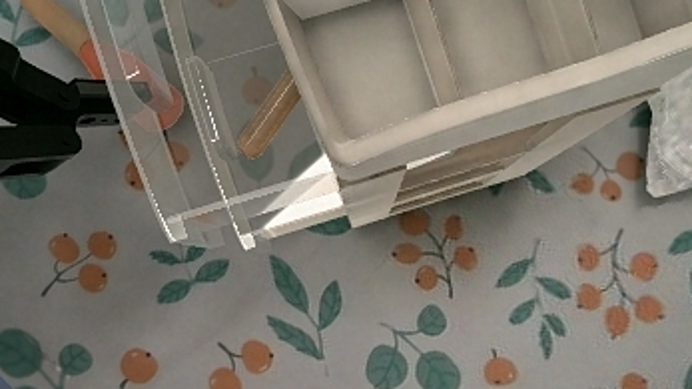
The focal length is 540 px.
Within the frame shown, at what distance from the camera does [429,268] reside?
38.5 cm

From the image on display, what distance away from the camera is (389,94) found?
0.205 metres

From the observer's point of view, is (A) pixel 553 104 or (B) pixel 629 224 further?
(B) pixel 629 224

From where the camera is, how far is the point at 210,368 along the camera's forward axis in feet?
1.250

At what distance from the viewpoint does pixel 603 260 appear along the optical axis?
1.248ft

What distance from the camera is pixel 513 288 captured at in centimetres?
38.0

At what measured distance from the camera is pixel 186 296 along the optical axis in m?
0.389

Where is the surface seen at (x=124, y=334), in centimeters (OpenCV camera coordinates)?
(-15.4, 9.9, 38.7)

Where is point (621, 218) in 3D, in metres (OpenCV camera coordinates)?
(0.206, 0.018, 0.384)

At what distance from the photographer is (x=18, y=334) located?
390 millimetres

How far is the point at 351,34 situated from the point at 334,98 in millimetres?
25

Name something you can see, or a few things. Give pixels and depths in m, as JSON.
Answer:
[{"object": "wooden stick", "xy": [268, 116], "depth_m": 0.260}]

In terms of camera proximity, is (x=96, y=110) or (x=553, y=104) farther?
(x=96, y=110)

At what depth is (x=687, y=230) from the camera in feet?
1.250

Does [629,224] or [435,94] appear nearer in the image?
[435,94]

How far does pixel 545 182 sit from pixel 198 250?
0.257 meters

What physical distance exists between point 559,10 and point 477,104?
0.051 meters

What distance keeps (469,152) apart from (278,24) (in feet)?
0.403
